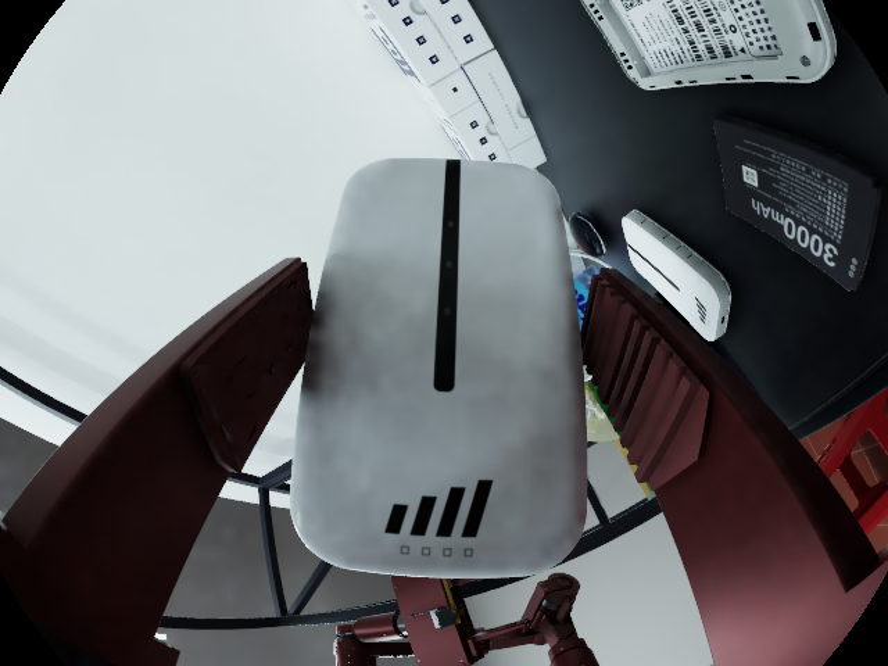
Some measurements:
fingertip-nearest of the black rounded disc at pixel <588, 239>, the black battery at pixel <812, 193>: black battery
